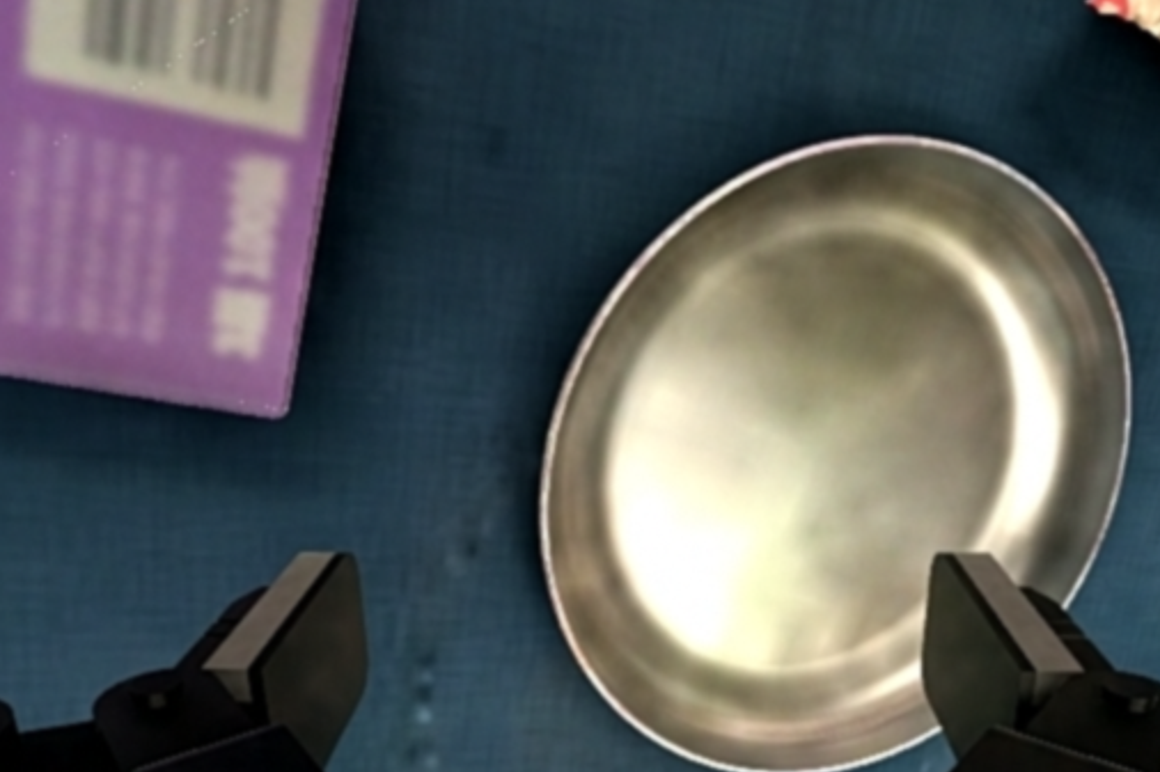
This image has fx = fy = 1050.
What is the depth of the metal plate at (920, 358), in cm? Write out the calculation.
Real size ≈ 13.7 cm
Opposite edges: (594, 684), (1070, 218)
Apparent size = √((1070 − 594)² + (684 − 218)²) = 666 px
Depth = focal length × real size / apparent size = 1050 × 13.7 / 666 = 21.6 cm
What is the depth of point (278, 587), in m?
0.132
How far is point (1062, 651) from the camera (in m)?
0.114
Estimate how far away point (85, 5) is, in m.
0.133
